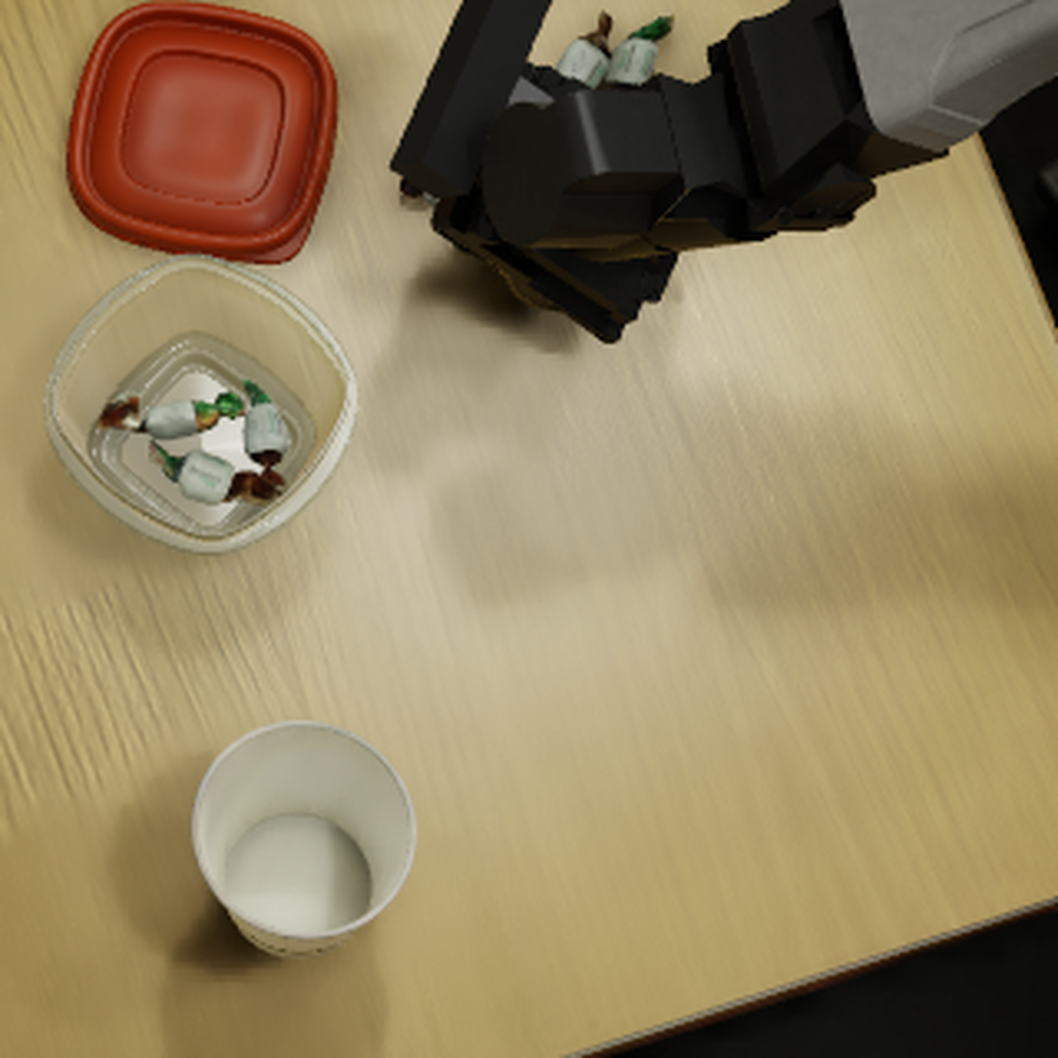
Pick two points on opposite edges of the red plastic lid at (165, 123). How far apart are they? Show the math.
Real span ≈ 11.5 cm
Edges: (73, 105), (333, 157)
Span in pixels = √((333 - 73)² + (157 - 105)²) = 265 px
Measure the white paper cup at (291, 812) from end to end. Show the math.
Real span ≈ 9.2 cm
Edges: (238, 738), (369, 922)
Span in pixels = √((369 - 238)² + (922 - 738)²) = 226 px
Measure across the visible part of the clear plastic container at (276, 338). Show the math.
Real span ≈ 12.3 cm
Edges: (97, 301), (305, 508)
Span in pixels = √((305 - 97)² + (508 - 301)²) = 293 px
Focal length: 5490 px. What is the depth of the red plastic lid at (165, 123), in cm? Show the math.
Distance from the camera = focal length · real span / span in pixels = 5490 · 11.5 / 265 = 238.2 cm
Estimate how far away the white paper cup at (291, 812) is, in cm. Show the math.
Distance from the camera = focal length · real span / span in pixels = 5490 · 9.2 / 226 = 223.5 cm
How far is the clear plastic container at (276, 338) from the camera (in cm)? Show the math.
Distance from the camera = focal length · real span / span in pixels = 5490 · 12.3 / 293 = 230.5 cm
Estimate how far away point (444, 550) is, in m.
2.34
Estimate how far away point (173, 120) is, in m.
2.39
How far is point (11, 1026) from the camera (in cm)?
227.7
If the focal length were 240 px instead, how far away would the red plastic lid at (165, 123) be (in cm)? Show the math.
Distance from the camera = focal length · real span / span in pixels = 240 · 11.5 / 265 = 10.4 cm
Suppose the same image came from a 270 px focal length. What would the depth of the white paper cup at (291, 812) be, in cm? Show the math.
Distance from the camera = focal length · real span / span in pixels = 270 · 9.2 / 226 = 11.0 cm
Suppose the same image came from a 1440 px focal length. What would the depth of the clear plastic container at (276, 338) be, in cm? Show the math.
Distance from the camera = focal length · real span / span in pixels = 1440 · 12.3 / 293 = 60.5 cm
